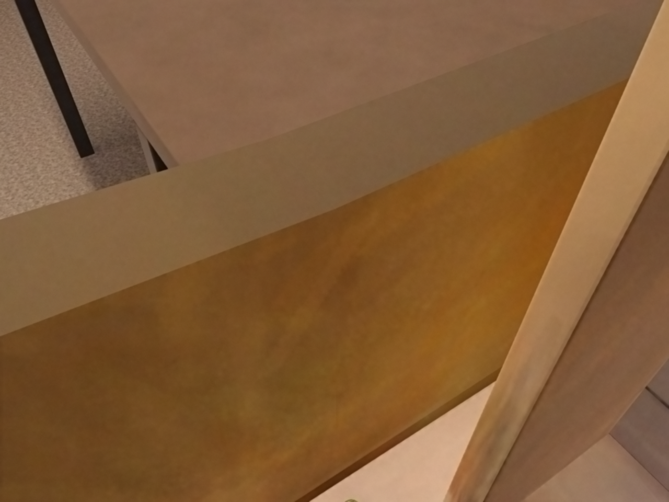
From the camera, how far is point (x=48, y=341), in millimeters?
88 mm.
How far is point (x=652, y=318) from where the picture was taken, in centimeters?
12.1 cm.
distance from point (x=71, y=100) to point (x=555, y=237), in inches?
54.2 in.
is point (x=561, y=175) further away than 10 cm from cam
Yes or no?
Yes.
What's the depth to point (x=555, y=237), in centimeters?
17.6 cm.
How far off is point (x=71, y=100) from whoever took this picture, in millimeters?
1316 mm.
